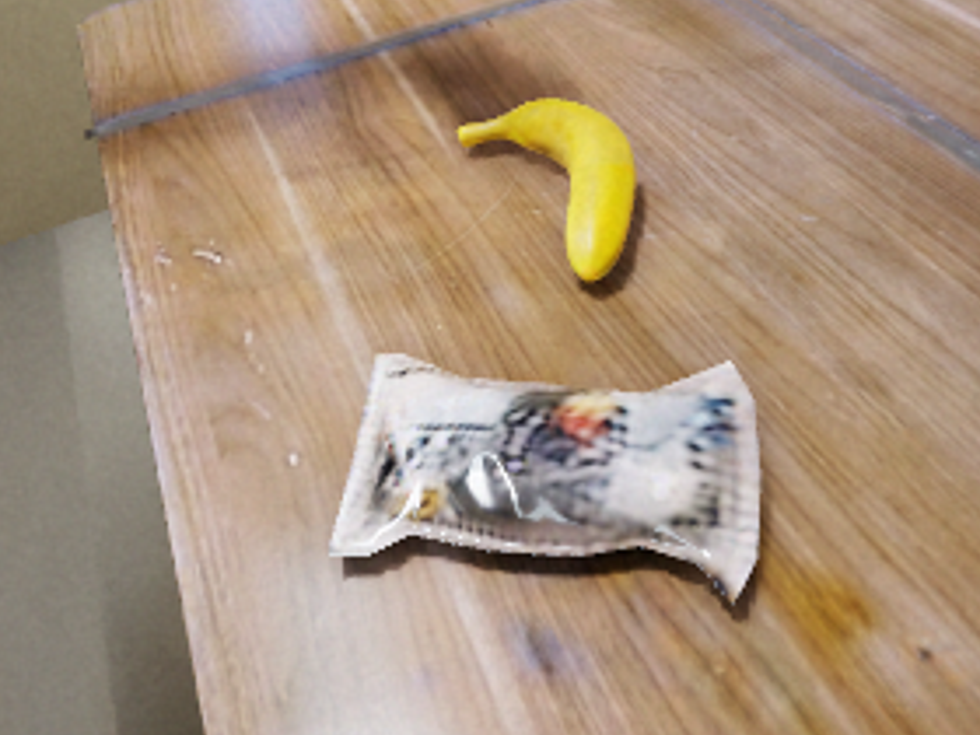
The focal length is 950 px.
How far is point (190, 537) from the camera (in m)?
0.424
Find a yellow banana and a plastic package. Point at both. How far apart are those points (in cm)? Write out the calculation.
Yellow banana: at (582, 131), depth ≈ 53.3 cm
Plastic package: at (463, 474), depth ≈ 39.6 cm
Gap across the image ≈ 19.3 cm
Depth gap = 53.3 − 39.6 = 13.7 cm
Straight-line distance = √(gap across the image² + depth gap²) = √(19.3² + 13.7²) = 23.7 cm
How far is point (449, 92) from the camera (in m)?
0.653
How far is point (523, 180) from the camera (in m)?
0.569
